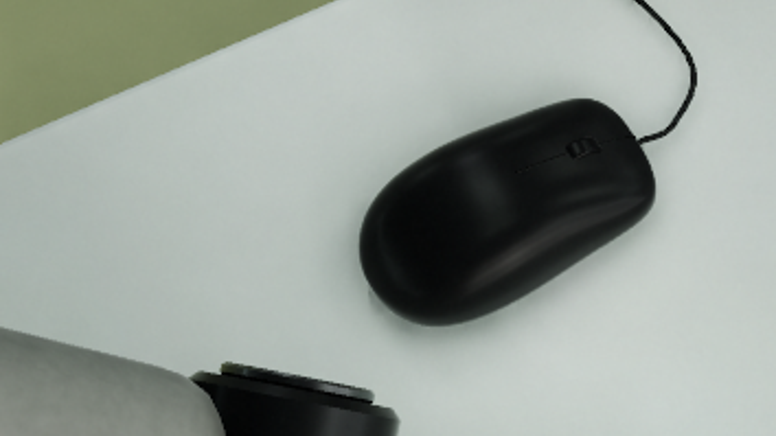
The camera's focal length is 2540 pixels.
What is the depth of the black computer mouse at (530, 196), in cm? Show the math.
Physical size ≈ 11.2 cm
Edges: (366, 279), (639, 143)
Apparent size = √((639 - 366)² + (279 - 143)²) = 305 px
Distance from the camera = focal length · physical size / apparent size = 2540 · 11.2 / 305 = 93.3 cm
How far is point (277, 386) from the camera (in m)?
0.718
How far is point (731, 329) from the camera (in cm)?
91.8
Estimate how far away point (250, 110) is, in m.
0.973
